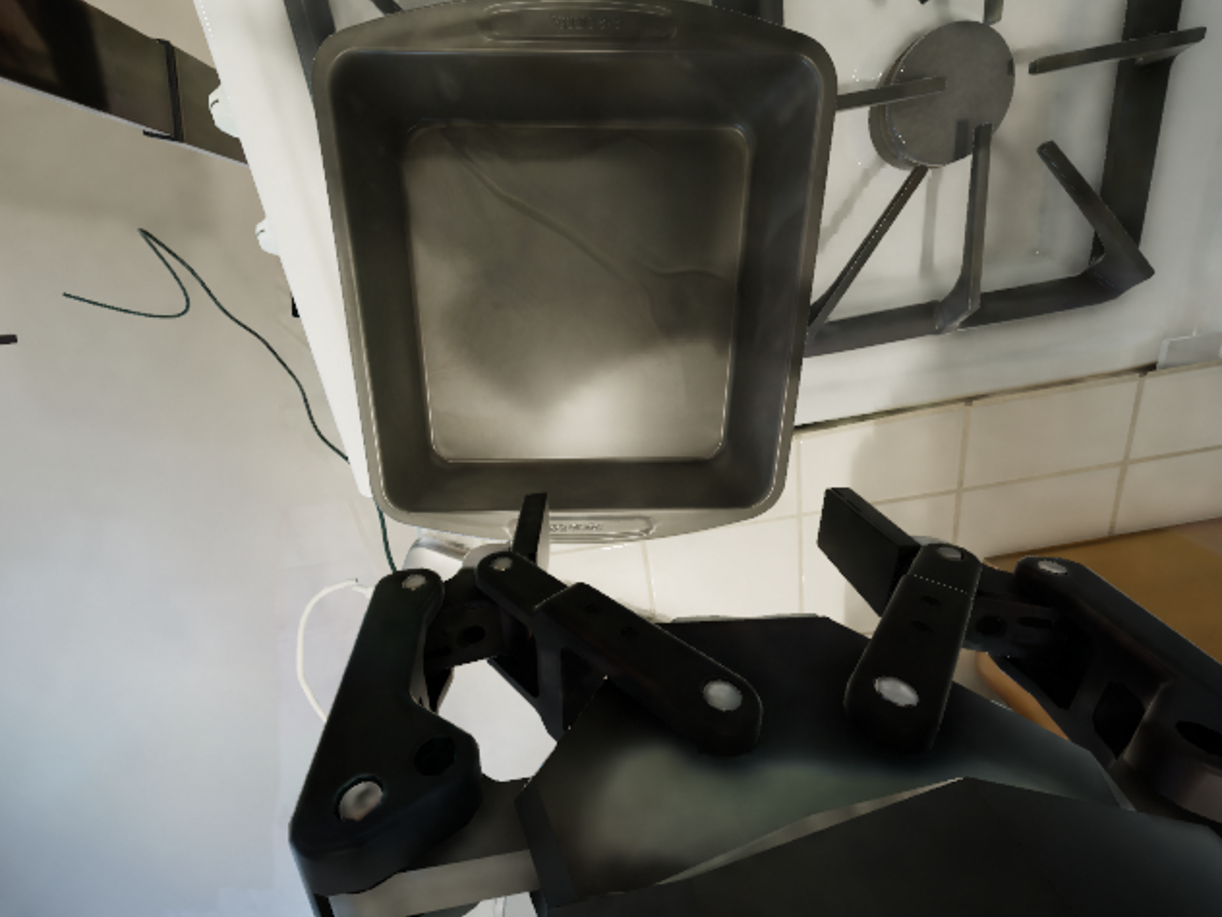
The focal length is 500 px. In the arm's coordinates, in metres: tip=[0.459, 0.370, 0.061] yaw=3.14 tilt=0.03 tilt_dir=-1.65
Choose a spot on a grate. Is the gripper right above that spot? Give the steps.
Grate: pixel (1149, 33)
Going straight down, the gripper lands at: (634, 404)
Offset right in the picture ≈ 0.278 m
Offset up in the picture ≈ 0.191 m
Picture right, in the arm's axes = (cos(yaw), sin(yaw)) = (cos(3.14), sin(3.14)) = (-1.000, 0.002)
Picture up, in the arm's axes = (-sin(yaw), cos(yaw)) = (-0.002, -1.000)
Move = offset right × picture right + offset up × picture up = 0.278 × (-1.000, 0.002) + 0.191 × (-0.002, -1.000) = (-0.278, -0.190) m
New position = tip + move = (0.459, 0.370) + (-0.278, -0.190) = (0.181, 0.180) m
Length of the move = √((-0.278)² + (-0.190)²) = 0.337 m
Lined up (within 0.02 m)? 0.337 ≥ 0.02, so no
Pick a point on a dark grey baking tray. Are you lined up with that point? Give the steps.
Dark grey baking tray: pixel (602, 273)
Going straight down, the gripper lands at: (634, 404)
Offset right in the picture ≈ -0.019 m
Offset up in the picture ≈ 0.074 m
Picture right, in the arm's axes = (cos(yaw), sin(yaw)) = (cos(3.14), sin(3.14)) = (-1.000, 0.002)
Picture up, in the arm's axes = (-sin(yaw), cos(yaw)) = (-0.002, -1.000)
Move = offset right × picture right + offset up × picture up = -0.019 × (-1.000, 0.002) + 0.074 × (-0.002, -1.000) = (0.019, -0.074) m
New position = tip + move = (0.459, 0.370) + (0.019, -0.074) = (0.478, 0.296) m
Length of the move = √(0.019² + (-0.074)²) = 0.076 m
Lined up (within 0.02 m)? 0.076 ≥ 0.02, so no
